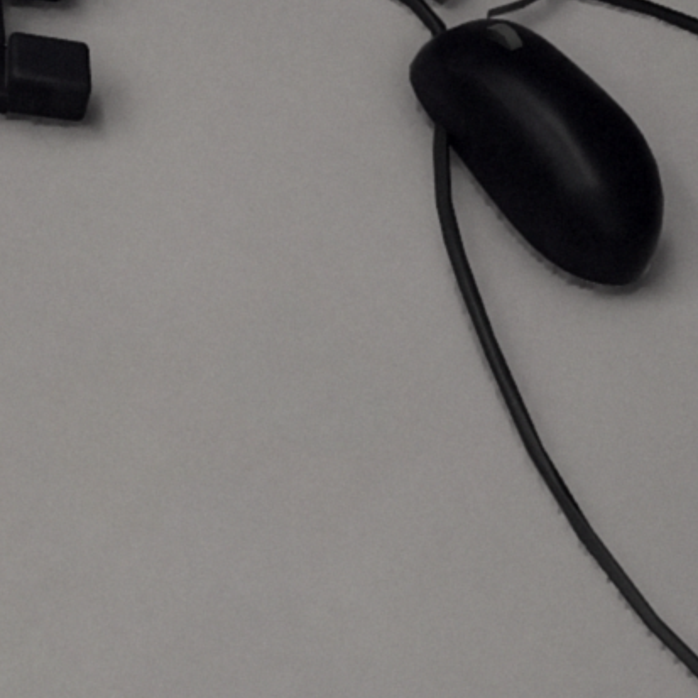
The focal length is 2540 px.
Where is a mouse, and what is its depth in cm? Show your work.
Pixel: (548, 185)
Opposite edges: (451, 27), (650, 266)
Size in the image = sqrt((650 - 451)^2 + (266 - 27)^2) = 311 px
Actual size ≈ 11.2 cm
Distance = focal length * actual size / size in the image = 2540 * 11.2 / 311 = 91.5 cm
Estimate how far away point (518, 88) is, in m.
0.872
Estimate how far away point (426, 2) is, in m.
0.934
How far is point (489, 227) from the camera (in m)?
0.884
